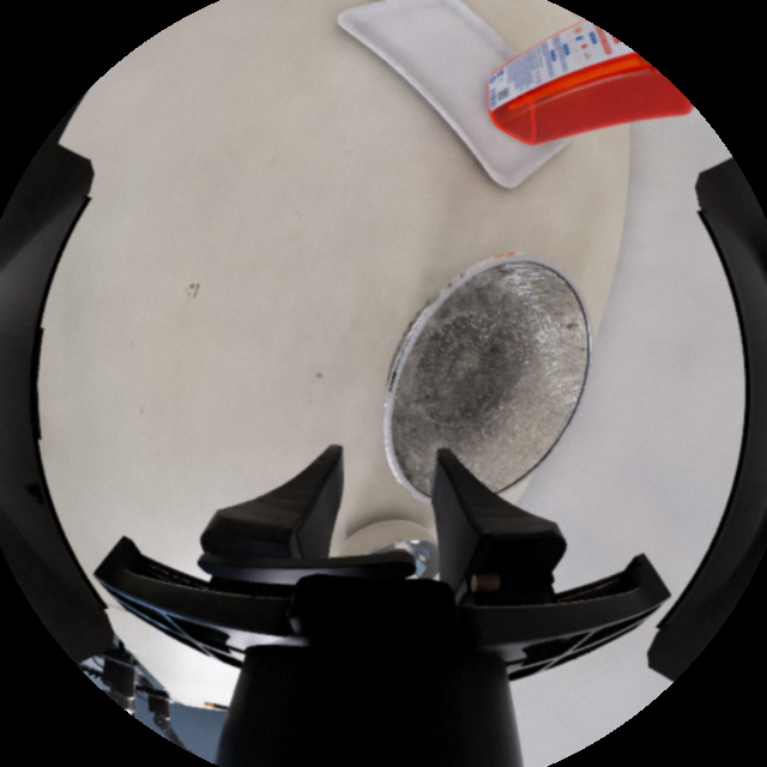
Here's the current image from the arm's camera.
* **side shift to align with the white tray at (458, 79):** Right by 3 inches
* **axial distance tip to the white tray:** 6 inches
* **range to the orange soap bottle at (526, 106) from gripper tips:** 12 inches
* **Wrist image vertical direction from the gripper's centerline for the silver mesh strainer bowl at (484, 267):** Up
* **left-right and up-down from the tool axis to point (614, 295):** Right by 13 inches, up by 4 inches
